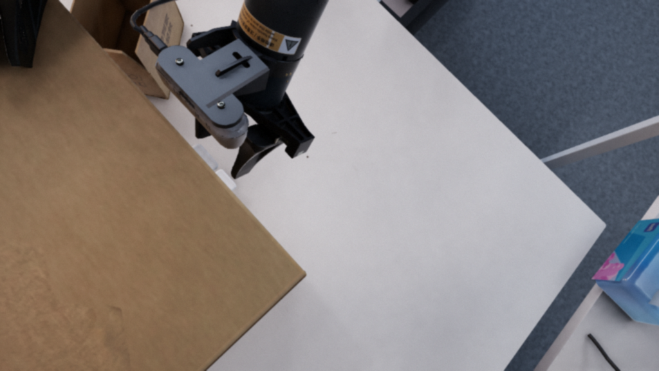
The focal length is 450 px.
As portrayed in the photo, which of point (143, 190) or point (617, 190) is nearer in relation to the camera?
point (143, 190)

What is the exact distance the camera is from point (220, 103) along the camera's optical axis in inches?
12.08

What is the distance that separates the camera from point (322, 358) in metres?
0.576

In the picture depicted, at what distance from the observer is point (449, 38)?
1.469 meters

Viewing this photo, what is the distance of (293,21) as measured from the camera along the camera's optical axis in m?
0.322

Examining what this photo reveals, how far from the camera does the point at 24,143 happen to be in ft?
1.002

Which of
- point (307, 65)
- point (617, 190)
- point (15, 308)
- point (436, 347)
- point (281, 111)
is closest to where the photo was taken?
point (15, 308)

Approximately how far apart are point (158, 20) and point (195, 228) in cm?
32.8

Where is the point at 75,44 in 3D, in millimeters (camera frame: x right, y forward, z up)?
(-180, 319, 100)

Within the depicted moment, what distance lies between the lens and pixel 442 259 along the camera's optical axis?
0.612 m

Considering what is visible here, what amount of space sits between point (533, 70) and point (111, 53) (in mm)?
1370

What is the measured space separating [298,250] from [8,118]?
362 mm

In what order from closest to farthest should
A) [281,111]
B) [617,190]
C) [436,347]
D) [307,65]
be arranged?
[281,111]
[436,347]
[307,65]
[617,190]

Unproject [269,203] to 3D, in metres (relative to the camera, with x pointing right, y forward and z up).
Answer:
(-0.079, 0.600, -0.024)

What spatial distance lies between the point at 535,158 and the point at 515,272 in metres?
0.167

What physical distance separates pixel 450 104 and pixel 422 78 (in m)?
0.054

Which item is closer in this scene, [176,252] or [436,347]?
[176,252]

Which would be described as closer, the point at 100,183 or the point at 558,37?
the point at 100,183

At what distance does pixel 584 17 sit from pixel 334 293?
1462 millimetres

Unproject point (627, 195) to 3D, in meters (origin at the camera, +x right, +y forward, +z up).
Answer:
(0.956, 1.449, -0.032)

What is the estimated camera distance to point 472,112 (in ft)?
2.131

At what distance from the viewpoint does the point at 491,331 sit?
1.981 ft

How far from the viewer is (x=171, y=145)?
1.035 feet
